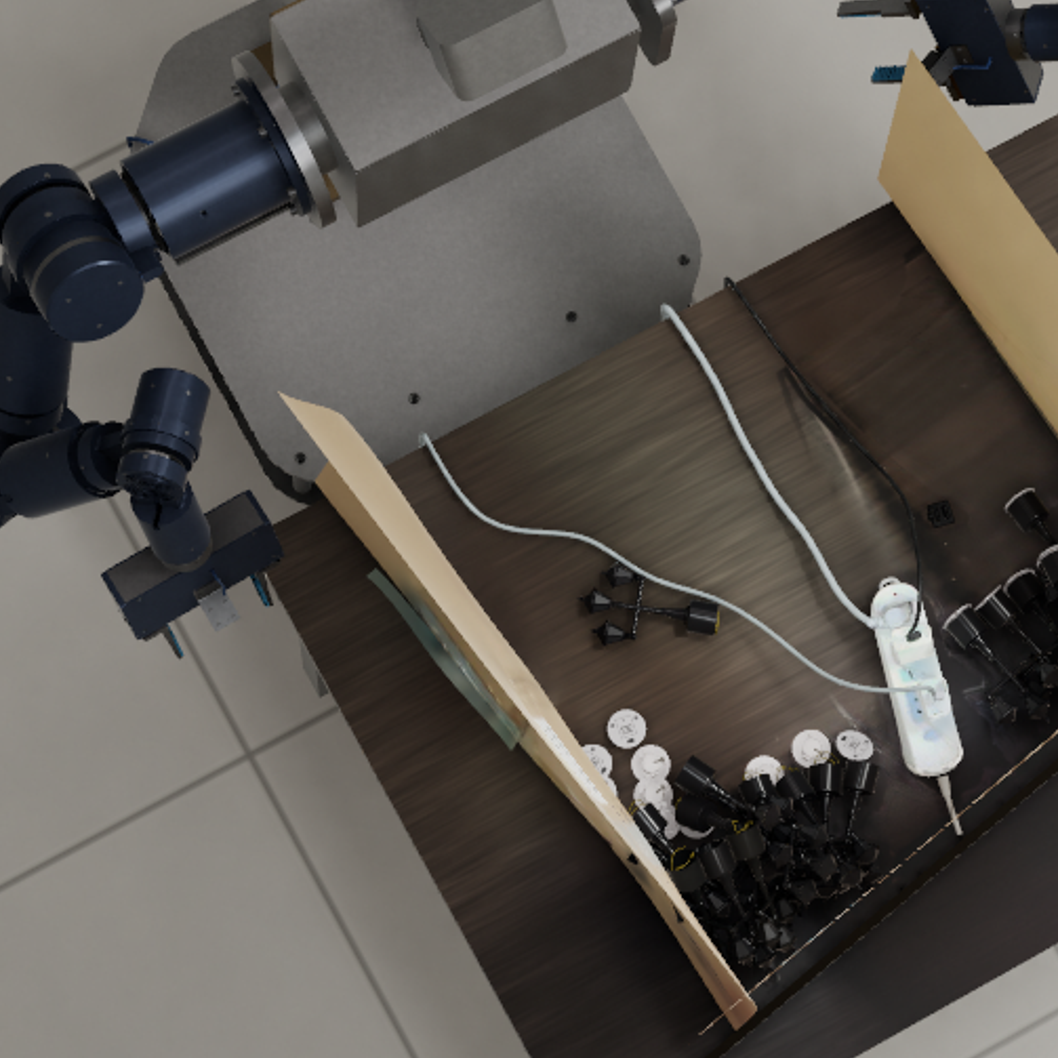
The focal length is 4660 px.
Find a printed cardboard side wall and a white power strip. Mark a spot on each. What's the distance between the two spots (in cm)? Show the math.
Printed cardboard side wall: at (373, 491), depth ≈ 432.1 cm
White power strip: at (934, 758), depth ≈ 467.9 cm
Gap in the image plane ≈ 58.8 cm
Depth gap = 467.9 − 432.1 = 35.8 cm
Distance = √(gap in the image plane² + depth gap²) = √(58.8² + 35.8²) = 68.8 cm
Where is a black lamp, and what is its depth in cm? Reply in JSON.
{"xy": [1054, 564], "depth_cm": 467.9}
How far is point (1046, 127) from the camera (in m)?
4.85
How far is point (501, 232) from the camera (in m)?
5.12
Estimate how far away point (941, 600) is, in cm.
473.9
